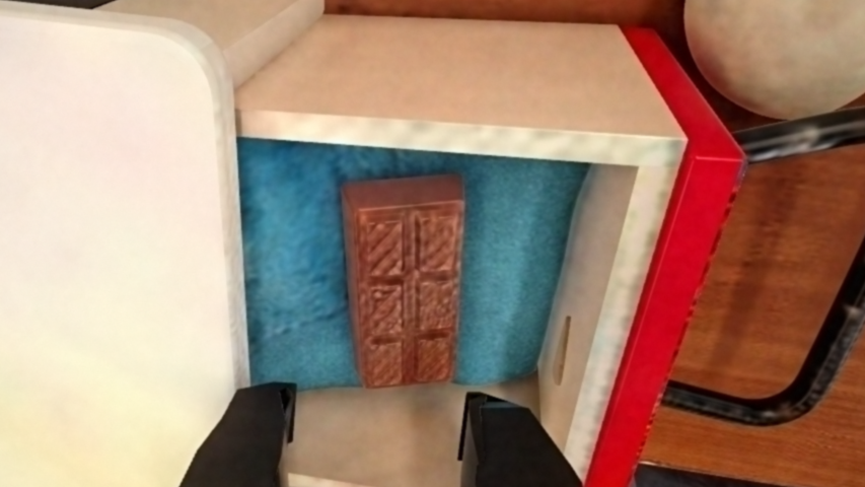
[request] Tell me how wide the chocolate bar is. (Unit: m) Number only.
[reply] 0.031
